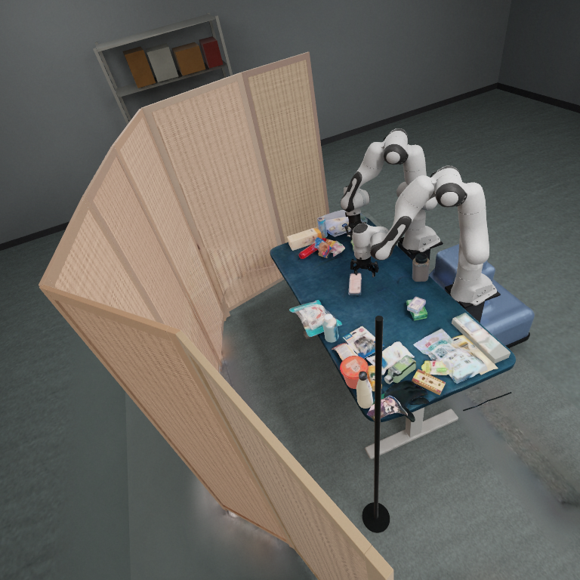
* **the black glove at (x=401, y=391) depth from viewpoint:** 1.67 m.
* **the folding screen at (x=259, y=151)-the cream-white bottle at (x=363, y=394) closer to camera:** The cream-white bottle.
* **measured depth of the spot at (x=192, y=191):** 2.57 m.
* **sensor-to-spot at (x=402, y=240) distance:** 2.43 m.
